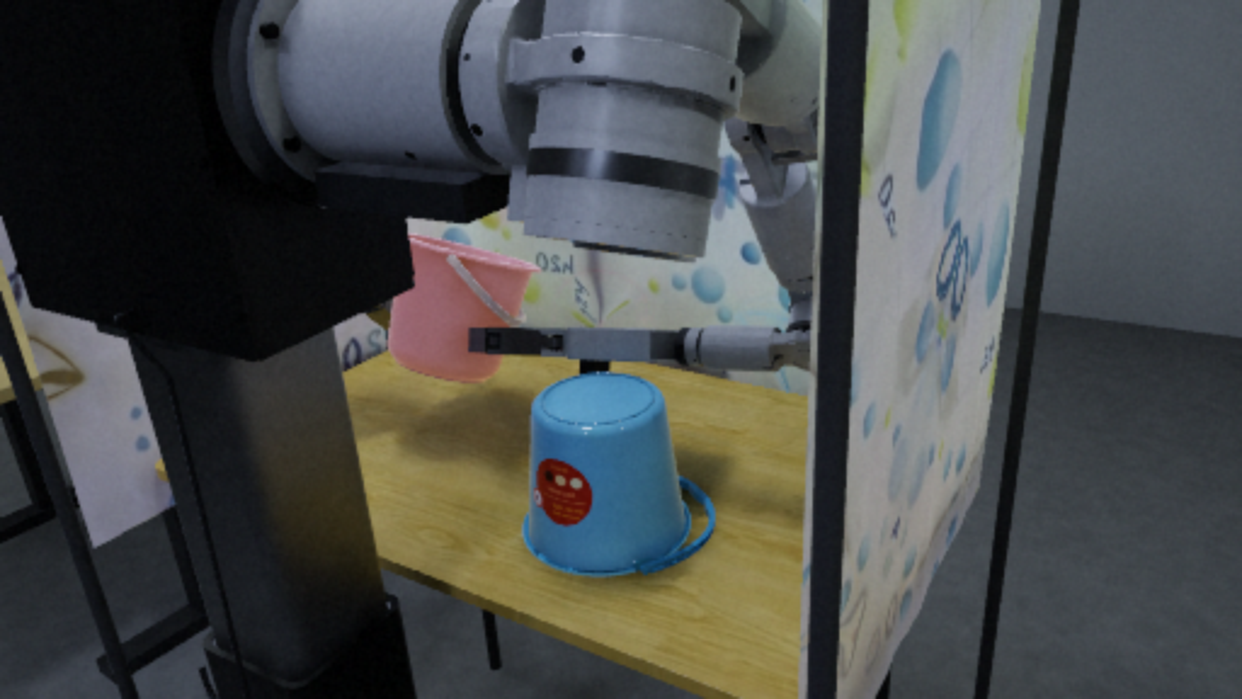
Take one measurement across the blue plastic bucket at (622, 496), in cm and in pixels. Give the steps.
Physical size ~ 23.1 cm
Opposite edges: (618, 373), (618, 575)
Apparent size = 575 - 373 = 202 px
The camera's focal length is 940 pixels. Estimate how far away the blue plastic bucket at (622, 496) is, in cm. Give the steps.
Distance = focal length * physical size / apparent size = 940 * 23.1 / 202 = 107.5 cm
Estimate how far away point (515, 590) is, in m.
1.028
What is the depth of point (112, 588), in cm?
229.8
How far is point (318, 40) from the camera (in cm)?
56.0
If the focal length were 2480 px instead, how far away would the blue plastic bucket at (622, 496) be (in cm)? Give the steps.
Distance = focal length * physical size / apparent size = 2480 * 23.1 / 202 = 283.6 cm
